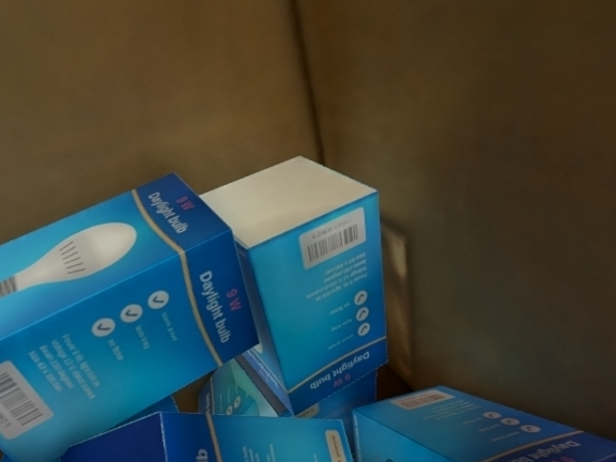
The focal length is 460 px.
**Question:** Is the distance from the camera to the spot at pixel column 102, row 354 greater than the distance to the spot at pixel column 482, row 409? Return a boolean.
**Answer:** false

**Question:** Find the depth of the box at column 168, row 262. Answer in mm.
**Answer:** 157 mm

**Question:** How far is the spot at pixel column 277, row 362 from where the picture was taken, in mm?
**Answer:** 205 mm

